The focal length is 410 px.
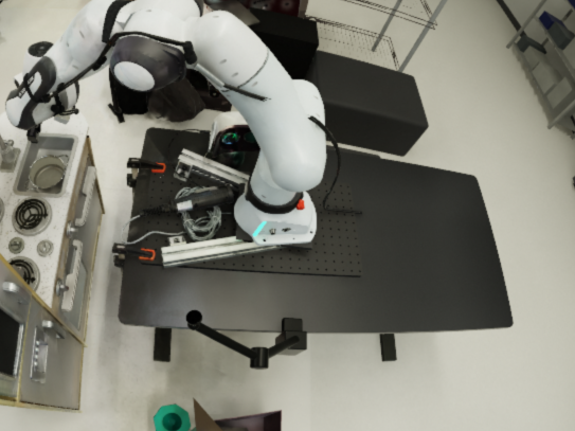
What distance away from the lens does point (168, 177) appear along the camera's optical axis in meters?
1.091

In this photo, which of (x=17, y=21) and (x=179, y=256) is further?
(x=17, y=21)

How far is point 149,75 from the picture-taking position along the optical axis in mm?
550

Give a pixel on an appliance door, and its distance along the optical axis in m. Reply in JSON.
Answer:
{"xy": [0, 298], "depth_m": 0.625}

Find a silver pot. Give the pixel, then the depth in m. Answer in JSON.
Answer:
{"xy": [45, 166], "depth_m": 1.209}

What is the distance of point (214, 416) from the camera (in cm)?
145.6

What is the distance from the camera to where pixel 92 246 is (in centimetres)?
154.9

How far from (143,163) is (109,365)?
2.901 feet

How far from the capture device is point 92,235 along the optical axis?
1536mm

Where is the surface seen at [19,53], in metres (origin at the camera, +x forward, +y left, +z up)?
(2.029, 1.669, 1.039)

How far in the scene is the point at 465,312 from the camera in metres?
1.168

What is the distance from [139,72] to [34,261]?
2.537ft

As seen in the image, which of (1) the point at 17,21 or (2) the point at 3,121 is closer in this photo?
(2) the point at 3,121

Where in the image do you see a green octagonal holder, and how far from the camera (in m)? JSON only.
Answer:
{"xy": [172, 424], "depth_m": 1.280}

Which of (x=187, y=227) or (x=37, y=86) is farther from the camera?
(x=187, y=227)

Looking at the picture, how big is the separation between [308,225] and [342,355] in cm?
94.3

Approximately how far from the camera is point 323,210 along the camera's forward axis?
1180 millimetres

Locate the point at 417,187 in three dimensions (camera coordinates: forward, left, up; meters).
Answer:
(1.353, -0.449, 0.096)

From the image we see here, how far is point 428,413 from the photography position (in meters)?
1.696

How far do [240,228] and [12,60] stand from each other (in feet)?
6.885
